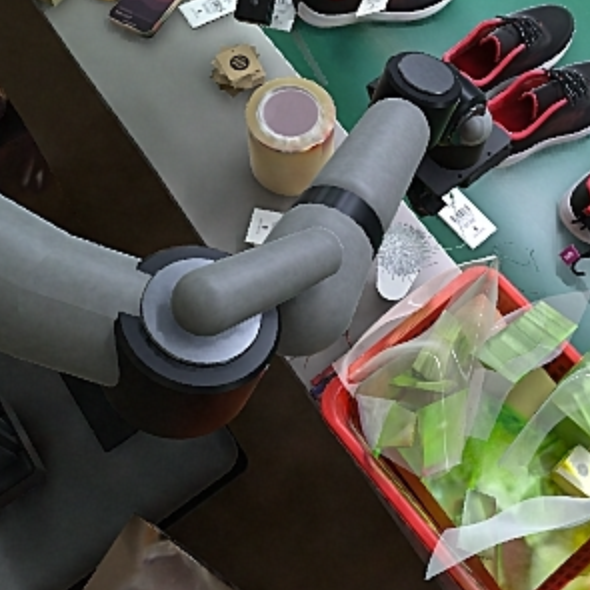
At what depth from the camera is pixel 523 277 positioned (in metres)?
1.03

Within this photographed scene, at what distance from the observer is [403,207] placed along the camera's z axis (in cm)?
104.9

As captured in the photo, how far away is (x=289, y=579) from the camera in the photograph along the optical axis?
1.60m

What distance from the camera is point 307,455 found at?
1673 millimetres

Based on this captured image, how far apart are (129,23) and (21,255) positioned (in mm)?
808

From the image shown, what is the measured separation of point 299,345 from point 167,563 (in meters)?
0.83

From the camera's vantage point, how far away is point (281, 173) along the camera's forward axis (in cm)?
100.0

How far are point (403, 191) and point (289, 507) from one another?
46.75 inches

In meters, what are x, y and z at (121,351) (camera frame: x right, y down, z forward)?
(-0.084, 0.025, 0.420)

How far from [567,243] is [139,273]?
758 millimetres

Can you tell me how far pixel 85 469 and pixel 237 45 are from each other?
0.78 m

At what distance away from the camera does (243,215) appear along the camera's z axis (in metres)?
1.05

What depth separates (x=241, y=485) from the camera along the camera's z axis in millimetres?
1657

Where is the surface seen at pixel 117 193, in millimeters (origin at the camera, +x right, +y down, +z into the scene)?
(-398, -237, 1874)

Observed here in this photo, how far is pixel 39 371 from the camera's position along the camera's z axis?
60.27 inches

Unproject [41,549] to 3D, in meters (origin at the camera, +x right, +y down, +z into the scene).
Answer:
(-0.399, 0.395, 1.433)

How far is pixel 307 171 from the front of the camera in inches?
39.34
